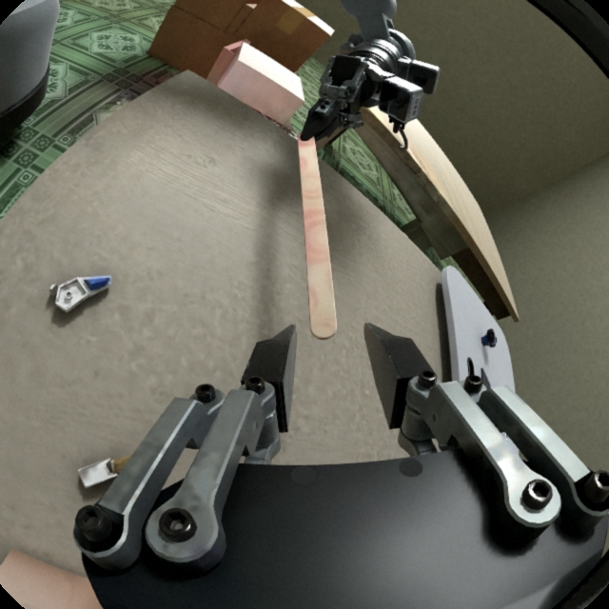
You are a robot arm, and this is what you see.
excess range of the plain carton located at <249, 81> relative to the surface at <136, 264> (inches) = 10
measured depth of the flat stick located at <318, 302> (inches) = 6
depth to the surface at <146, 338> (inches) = 5
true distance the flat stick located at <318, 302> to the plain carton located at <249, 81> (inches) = 19
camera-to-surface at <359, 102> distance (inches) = 10
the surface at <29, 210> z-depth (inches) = 4
